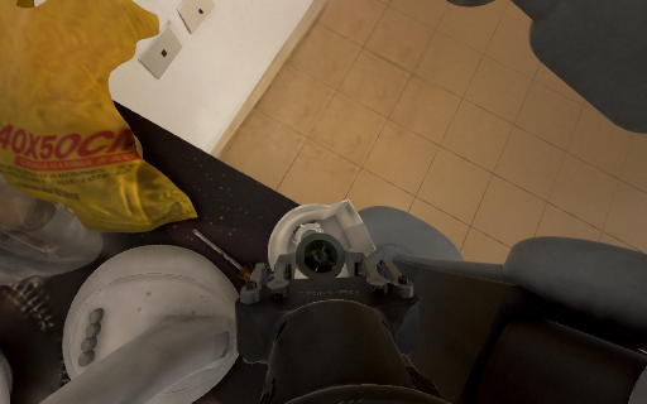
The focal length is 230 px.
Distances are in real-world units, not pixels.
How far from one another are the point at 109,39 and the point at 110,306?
0.33 m

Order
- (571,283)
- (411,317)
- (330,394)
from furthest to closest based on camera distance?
1. (571,283)
2. (411,317)
3. (330,394)

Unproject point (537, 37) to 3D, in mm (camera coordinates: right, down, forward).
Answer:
(156, -120, 165)

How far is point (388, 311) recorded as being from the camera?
102mm

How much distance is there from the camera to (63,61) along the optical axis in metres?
0.25

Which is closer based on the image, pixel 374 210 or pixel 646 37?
pixel 646 37

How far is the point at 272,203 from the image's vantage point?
0.36 metres

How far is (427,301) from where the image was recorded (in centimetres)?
38.3

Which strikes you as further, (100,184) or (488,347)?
(100,184)

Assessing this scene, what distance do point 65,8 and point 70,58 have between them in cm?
4.9

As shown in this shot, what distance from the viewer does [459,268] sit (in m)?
0.36

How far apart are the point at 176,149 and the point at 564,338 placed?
0.50 meters

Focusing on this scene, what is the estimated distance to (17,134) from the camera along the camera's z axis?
260 mm

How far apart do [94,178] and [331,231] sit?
309mm

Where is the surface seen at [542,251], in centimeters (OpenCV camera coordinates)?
(20.6, 4.7, 21.2)

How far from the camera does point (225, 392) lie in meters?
0.33

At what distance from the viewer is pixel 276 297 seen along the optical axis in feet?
0.36
